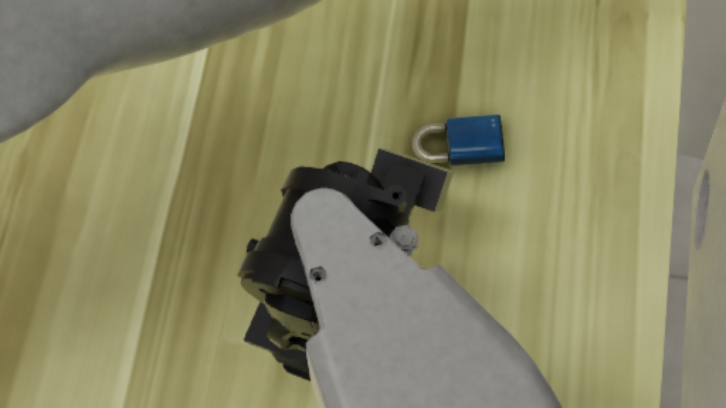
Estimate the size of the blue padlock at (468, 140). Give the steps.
Real span: about 6.0 cm
Opposite edges: (412, 145), (503, 138)
Apparent span = sqrt((503 - 412)^2 + (145 - 138)^2) = 91 px
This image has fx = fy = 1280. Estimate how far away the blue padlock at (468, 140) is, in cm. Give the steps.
Distance from the camera = focal length * real span / apparent span = 1280 * 6.0 / 91 = 84.4 cm
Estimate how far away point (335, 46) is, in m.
0.914
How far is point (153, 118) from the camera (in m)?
0.897
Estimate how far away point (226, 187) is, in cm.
86.8
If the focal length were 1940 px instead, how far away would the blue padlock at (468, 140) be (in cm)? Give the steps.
Distance from the camera = focal length * real span / apparent span = 1940 * 6.0 / 91 = 127.9 cm
